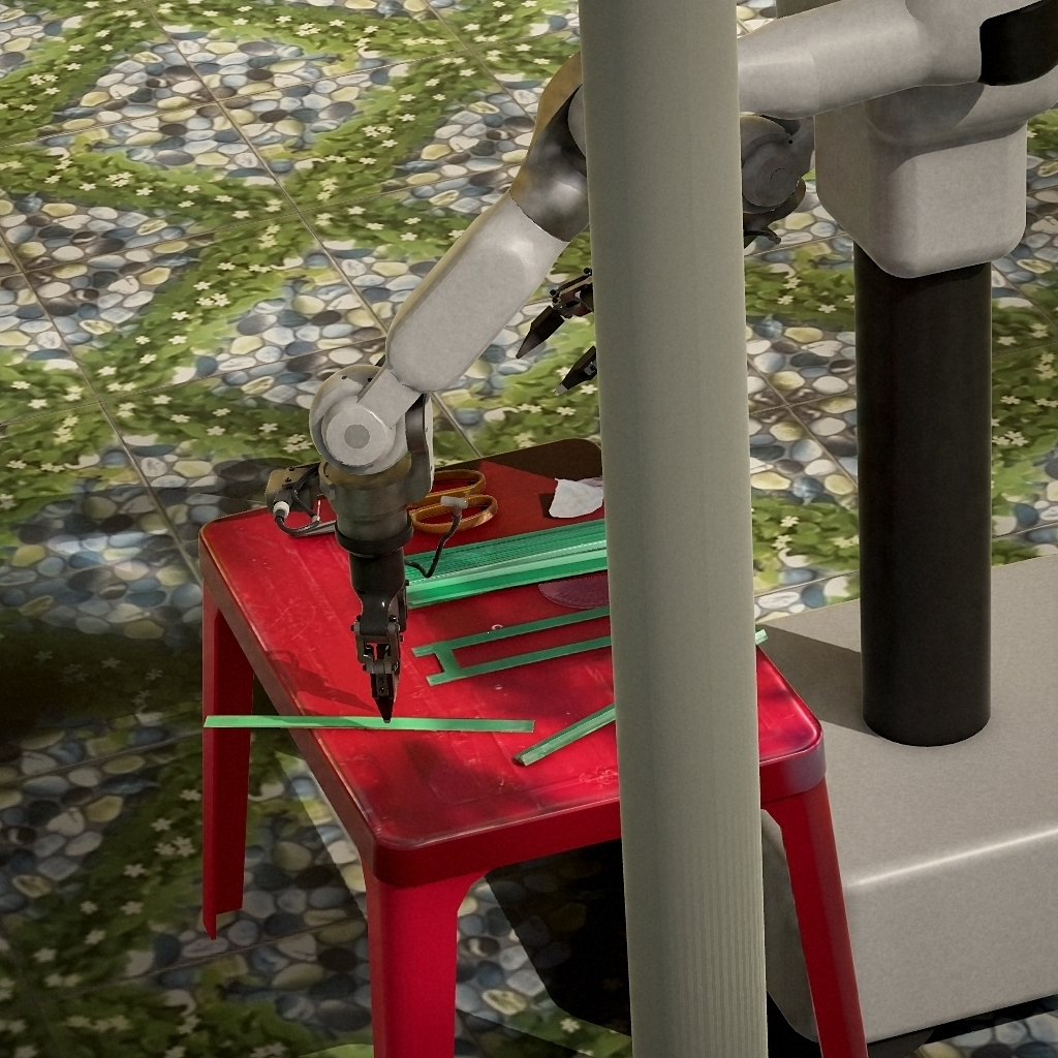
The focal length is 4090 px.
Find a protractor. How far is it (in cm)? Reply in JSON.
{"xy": [586, 589], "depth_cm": 392.7}
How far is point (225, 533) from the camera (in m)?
4.058
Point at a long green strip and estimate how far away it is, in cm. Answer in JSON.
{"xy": [426, 595], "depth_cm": 393.0}
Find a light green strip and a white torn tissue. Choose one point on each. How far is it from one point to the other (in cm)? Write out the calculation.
Light green strip: pixel (440, 724), depth ≈ 373.8 cm
White torn tissue: pixel (590, 495), depth ≈ 406.8 cm
Difference across the image ≈ 25.6 cm
Depth difference = 406.8 − 373.8 = 33.0 cm
Total distance = √(difference across the image² + depth difference²) = √(25.6² + 33.0²) = 41.8 cm
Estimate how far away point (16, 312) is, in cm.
554.3
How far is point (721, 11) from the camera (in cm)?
221.2
